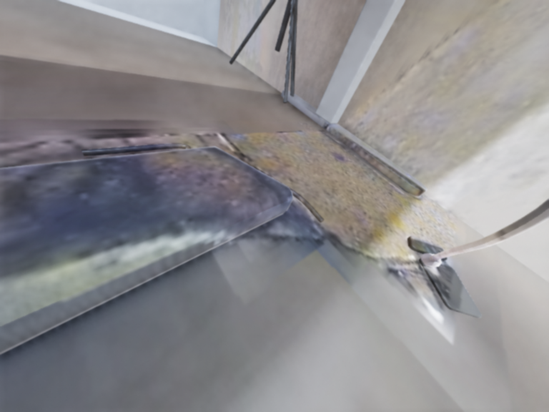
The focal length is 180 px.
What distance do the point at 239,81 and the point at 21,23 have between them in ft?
1.97

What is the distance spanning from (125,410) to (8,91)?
482 millimetres

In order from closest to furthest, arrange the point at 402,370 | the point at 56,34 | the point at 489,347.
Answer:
the point at 402,370
the point at 489,347
the point at 56,34

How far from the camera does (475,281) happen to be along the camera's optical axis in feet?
1.06

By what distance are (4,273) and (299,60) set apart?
3.094ft

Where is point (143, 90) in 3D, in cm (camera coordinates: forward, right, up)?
(42.4, -31.7, 27.9)

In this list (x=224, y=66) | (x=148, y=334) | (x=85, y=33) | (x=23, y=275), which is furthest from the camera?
(x=224, y=66)

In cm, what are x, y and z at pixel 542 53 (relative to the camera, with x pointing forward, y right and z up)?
(34.4, 52.6, 30.0)

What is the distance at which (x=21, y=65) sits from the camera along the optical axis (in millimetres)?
338

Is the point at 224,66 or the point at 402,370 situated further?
the point at 224,66

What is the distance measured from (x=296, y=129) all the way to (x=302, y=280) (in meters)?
0.49

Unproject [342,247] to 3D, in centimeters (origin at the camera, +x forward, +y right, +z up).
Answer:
(27.5, 10.6, -6.6)

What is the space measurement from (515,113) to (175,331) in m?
0.72

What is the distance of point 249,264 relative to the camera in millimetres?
209

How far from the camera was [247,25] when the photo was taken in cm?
90.3

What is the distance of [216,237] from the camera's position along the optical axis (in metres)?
0.18

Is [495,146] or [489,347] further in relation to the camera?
[495,146]

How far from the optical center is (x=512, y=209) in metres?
0.42

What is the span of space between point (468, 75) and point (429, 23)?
0.17 meters

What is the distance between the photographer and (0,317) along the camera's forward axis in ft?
0.32

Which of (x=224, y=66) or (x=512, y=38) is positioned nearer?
(x=512, y=38)

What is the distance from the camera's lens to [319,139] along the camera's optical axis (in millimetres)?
574

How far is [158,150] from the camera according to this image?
0.29m
